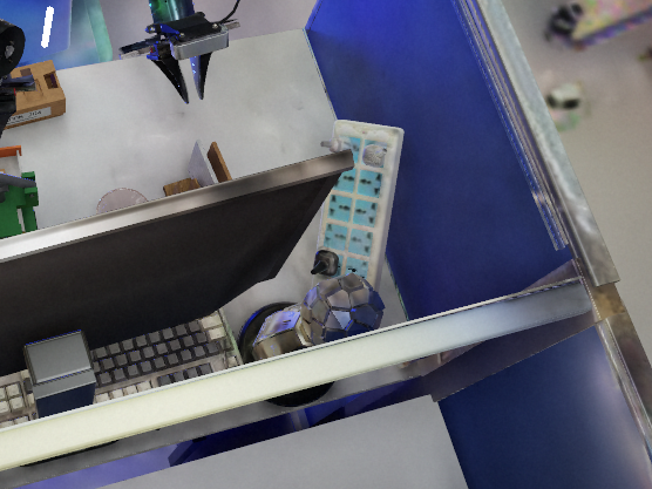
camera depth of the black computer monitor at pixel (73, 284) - 2.8 ft.
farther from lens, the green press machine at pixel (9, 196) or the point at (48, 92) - The point at (48, 92).
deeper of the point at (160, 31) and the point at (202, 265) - The point at (160, 31).
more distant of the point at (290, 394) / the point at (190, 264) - The point at (290, 394).
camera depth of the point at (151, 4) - 4.0 ft.
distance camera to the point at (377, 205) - 4.3 ft.
